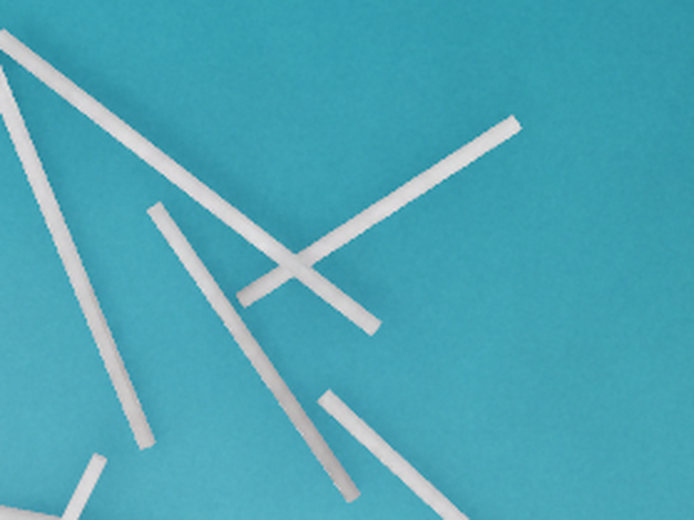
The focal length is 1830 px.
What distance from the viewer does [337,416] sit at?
23.1 cm

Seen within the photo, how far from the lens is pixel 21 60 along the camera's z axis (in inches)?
8.82

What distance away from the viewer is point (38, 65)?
224 millimetres

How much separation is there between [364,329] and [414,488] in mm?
22

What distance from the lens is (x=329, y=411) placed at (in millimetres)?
231

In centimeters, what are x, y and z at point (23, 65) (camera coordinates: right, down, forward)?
(-3.9, -2.4, 22.5)

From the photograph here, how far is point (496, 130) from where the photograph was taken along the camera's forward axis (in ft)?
0.749

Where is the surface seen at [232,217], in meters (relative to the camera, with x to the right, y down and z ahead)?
(-0.014, -0.005, 0.226)

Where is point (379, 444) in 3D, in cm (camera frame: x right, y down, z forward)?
(0.4, 2.3, 23.1)

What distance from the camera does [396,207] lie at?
229 millimetres

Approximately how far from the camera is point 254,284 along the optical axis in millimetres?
230

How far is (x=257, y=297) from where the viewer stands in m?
0.230

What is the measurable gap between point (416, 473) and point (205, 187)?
0.148ft

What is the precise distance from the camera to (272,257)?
227 millimetres
